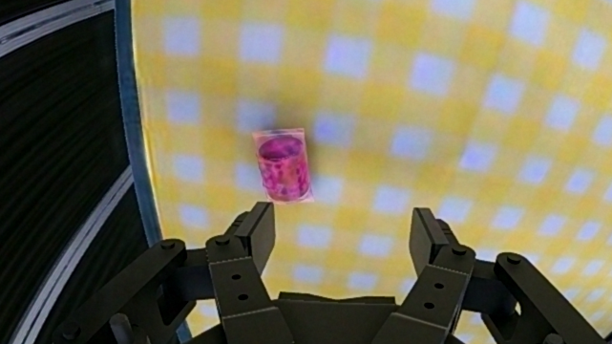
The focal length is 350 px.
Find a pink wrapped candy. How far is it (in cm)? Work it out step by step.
Position in the image: (289, 175)
Edge pixels: (277, 129), (288, 204)
Span in pixels = √((288 - 277)² + (204 - 129)²) = 76 px
True span ≈ 5.2 cm
Depth = focal length × true span / span in pixels = 350 × 5.2 / 76 = 23.9 cm
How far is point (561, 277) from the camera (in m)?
0.34
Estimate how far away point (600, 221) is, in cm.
28.3
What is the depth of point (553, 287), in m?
0.09
